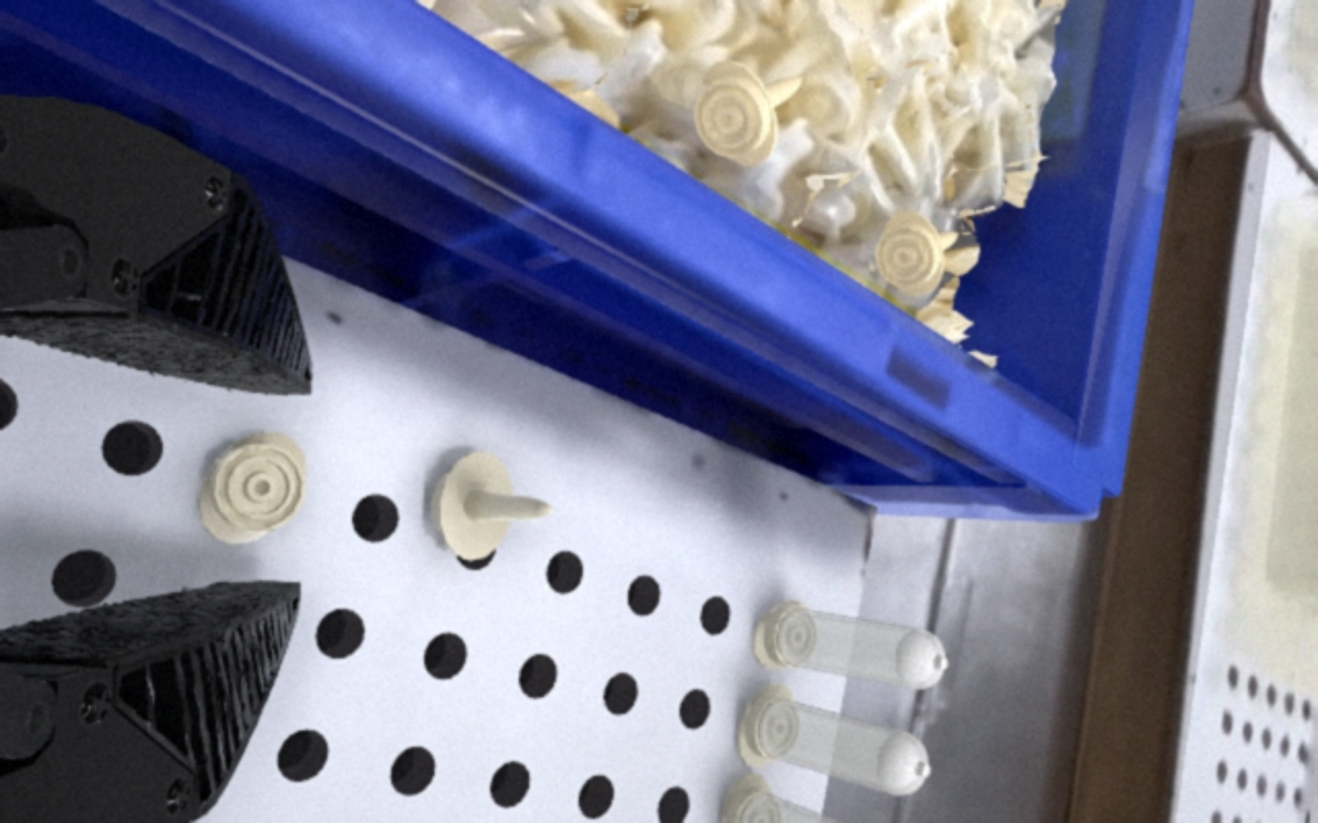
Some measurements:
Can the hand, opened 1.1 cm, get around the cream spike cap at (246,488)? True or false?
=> false
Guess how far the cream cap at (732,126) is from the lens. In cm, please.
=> It's 22.2 cm away.
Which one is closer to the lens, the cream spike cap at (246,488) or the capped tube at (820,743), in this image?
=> The cream spike cap sits closer.
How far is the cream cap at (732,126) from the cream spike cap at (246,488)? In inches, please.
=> Estimated: 4.9 in.
